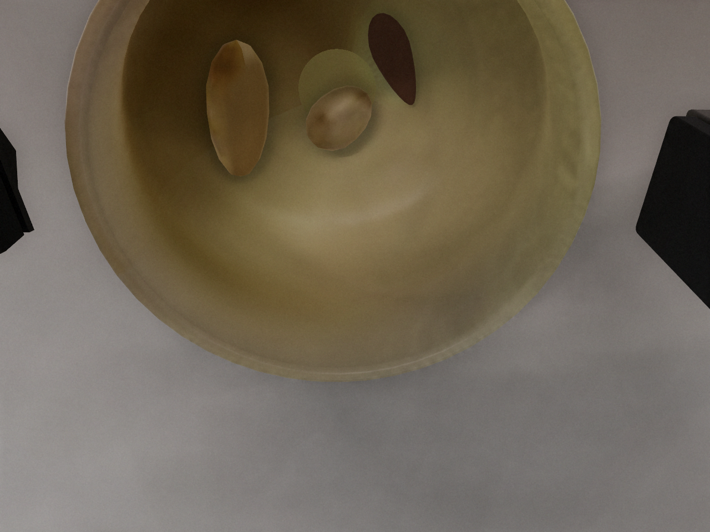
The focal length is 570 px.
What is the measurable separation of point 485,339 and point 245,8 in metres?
0.105

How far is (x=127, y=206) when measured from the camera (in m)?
0.084

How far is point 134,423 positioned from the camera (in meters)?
0.174

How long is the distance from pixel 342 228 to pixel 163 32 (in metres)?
0.053

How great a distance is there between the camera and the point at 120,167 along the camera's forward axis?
0.274 ft

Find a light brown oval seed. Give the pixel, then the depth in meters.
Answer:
(334, 115), 0.111 meters

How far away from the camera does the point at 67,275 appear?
0.146 metres

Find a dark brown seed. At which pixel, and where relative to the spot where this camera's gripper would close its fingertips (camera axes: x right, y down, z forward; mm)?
[398, 49], offset (11, -28, 24)

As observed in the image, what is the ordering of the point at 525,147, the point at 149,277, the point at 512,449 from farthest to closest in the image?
the point at 512,449
the point at 525,147
the point at 149,277

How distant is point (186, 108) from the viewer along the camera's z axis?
4.46 inches

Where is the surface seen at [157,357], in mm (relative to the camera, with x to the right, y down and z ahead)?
(-56, 26, 161)

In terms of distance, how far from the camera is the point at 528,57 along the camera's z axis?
0.333 ft

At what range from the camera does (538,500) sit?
199 mm

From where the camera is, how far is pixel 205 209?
4.64 inches

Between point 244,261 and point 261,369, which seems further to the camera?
point 244,261

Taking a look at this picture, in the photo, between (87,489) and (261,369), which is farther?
(87,489)

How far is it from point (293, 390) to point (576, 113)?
0.121 m

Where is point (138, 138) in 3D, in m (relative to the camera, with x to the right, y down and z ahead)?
(-0.039, -0.023, 0.103)

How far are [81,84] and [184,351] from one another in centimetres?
10.5
